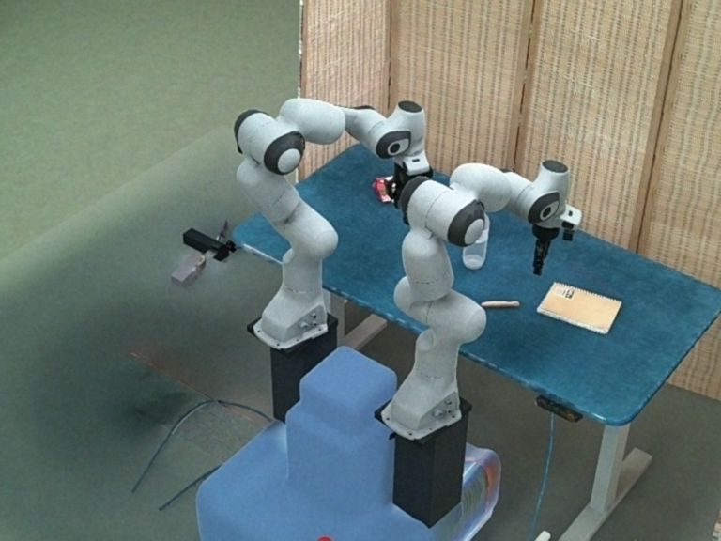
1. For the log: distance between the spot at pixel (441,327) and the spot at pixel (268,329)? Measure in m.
0.64 m
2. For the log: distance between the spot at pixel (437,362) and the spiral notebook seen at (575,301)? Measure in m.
0.69 m
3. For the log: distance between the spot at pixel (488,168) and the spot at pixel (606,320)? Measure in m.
0.89 m
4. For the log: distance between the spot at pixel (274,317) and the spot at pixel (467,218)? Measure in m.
0.87 m
